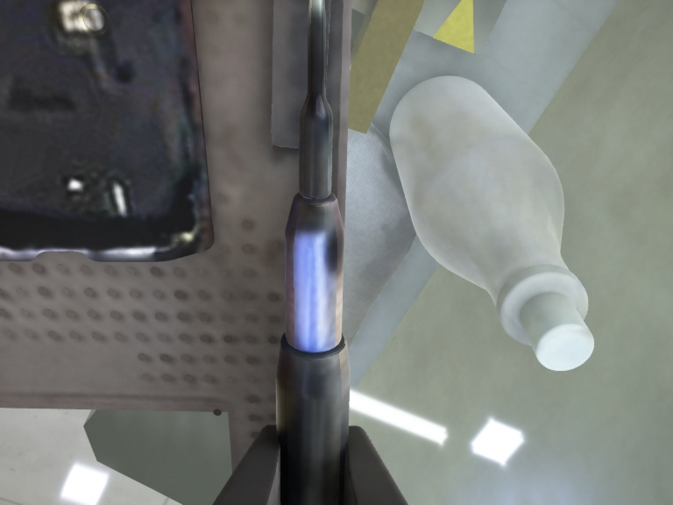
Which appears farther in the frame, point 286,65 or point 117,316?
point 117,316

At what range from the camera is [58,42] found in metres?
0.088

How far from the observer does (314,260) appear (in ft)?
0.264

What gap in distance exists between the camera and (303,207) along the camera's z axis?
3.10 inches

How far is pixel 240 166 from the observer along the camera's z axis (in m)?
0.098

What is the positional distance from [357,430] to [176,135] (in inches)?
2.15

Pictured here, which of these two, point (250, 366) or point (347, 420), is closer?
point (347, 420)

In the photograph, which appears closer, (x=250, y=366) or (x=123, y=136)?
(x=123, y=136)

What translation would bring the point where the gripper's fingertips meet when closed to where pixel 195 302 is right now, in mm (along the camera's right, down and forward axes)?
(-20, -26, 1)

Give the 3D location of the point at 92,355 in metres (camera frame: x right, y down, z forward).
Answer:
(-0.044, 0.019, 0.115)

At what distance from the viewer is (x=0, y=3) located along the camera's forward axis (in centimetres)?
8.5

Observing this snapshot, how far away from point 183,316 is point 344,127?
1.75 inches

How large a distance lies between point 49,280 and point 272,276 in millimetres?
38

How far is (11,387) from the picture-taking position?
0.386ft

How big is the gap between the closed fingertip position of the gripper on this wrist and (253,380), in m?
0.018

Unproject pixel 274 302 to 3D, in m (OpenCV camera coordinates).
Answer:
(-0.011, 0.009, 0.110)

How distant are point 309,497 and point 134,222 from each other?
51mm

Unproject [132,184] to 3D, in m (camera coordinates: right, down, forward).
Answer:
(-0.032, -0.011, 0.098)

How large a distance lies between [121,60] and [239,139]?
20mm

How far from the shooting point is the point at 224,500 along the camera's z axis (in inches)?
3.12

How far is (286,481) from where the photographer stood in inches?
3.88

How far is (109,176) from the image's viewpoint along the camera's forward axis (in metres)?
0.097
